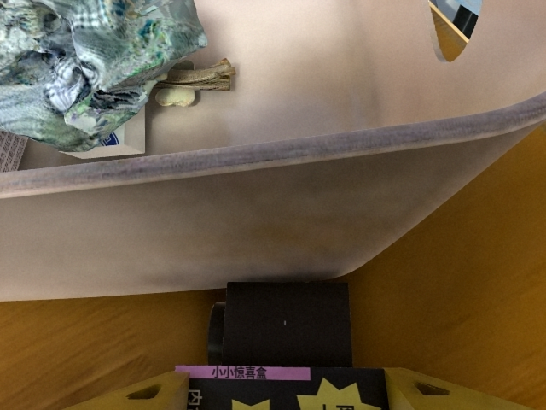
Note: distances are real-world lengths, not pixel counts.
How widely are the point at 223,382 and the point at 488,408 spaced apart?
0.05 meters

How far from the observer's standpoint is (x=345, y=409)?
0.08 m

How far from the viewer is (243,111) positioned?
6.99 inches

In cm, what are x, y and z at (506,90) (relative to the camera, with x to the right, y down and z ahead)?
(4.6, -2.3, 7.9)

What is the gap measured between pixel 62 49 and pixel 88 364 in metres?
0.11

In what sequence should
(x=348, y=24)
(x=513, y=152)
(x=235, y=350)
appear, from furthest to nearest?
(x=348, y=24) > (x=513, y=152) > (x=235, y=350)

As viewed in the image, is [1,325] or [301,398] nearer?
[301,398]

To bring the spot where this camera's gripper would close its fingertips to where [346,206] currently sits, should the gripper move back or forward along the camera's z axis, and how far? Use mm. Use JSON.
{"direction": "back", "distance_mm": 31}

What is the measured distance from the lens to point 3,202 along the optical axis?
1.73 inches

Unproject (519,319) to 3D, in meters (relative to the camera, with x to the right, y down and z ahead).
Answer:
(0.088, 0.041, 0.141)

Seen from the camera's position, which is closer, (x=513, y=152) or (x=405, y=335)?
(x=405, y=335)

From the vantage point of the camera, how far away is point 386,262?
151mm

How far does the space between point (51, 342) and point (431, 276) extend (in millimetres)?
142

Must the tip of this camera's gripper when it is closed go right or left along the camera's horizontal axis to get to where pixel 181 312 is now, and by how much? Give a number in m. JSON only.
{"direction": "left", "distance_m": 0.037}

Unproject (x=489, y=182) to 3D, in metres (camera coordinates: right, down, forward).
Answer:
(0.088, -0.009, 0.162)

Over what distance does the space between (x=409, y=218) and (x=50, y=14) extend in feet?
0.47

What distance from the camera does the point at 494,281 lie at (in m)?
0.15

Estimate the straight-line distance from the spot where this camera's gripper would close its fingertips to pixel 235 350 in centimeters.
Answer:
2.6

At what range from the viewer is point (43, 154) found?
173mm

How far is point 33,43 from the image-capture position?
13.1 cm

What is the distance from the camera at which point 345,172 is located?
0.154 ft

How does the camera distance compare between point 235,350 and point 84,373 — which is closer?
point 235,350

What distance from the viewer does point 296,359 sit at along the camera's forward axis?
111 millimetres

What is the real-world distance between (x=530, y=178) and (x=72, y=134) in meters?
0.18

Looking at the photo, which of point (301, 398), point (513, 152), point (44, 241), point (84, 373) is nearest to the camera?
point (44, 241)

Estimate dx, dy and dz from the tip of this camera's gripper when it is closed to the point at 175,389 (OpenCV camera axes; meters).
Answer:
(-0.022, -0.006, -0.013)

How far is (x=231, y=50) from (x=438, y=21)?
0.341 ft
